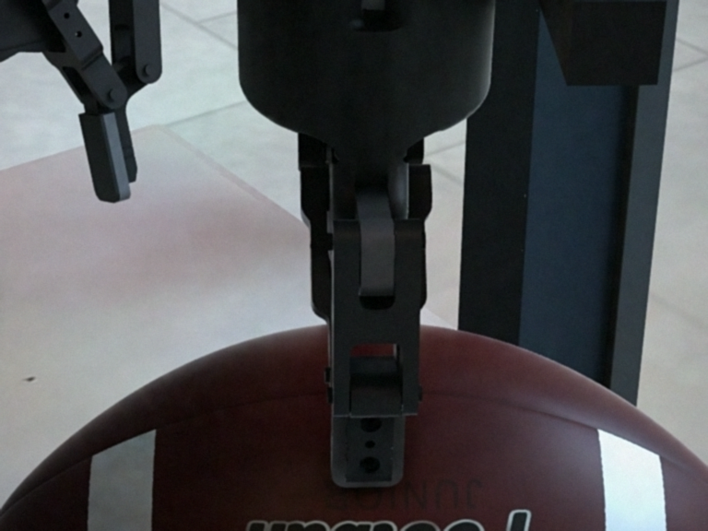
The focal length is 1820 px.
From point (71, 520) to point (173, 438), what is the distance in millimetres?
45

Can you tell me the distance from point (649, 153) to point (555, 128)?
0.234 feet

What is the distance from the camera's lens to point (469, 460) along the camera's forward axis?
575 mm

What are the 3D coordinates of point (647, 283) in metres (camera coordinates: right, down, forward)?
(0.164, 0.010, 1.018)

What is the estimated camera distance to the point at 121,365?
861 millimetres

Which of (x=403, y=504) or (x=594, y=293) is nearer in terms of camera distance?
(x=403, y=504)

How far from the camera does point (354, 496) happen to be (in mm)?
567

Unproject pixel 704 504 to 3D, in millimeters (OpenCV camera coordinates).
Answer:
(118, 81, 614)

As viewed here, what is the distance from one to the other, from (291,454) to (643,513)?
11.8 cm

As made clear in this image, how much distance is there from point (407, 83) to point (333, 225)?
0.148 feet

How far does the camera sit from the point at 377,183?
0.521 metres

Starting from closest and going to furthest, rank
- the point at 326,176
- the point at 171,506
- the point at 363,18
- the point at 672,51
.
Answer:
the point at 363,18 < the point at 326,176 < the point at 171,506 < the point at 672,51

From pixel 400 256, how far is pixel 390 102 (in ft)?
0.144

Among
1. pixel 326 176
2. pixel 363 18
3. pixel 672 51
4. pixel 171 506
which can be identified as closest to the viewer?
pixel 363 18

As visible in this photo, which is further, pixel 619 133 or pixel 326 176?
pixel 619 133

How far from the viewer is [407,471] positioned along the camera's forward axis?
570mm

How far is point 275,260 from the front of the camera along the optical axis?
3.103ft

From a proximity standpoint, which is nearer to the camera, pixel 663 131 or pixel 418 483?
pixel 418 483

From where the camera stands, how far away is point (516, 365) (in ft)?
2.004

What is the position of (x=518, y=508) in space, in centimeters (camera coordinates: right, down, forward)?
(5.2, 7.6, 57.4)

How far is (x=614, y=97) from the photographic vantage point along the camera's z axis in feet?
3.094

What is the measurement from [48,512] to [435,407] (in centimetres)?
13.5

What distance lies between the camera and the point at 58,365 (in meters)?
0.861
